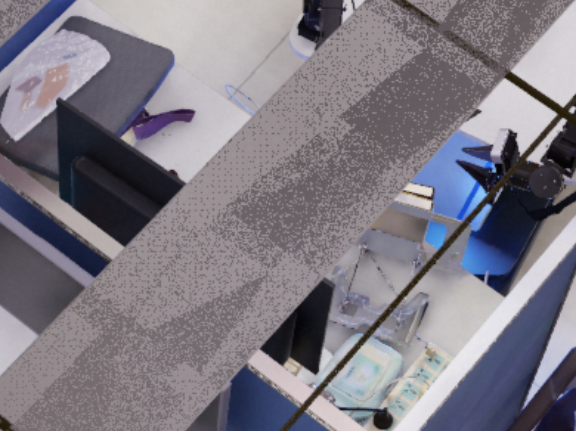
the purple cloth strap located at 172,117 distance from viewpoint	15 ft
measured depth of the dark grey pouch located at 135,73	15 ft
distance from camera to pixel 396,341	14 ft
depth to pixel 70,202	14 ft
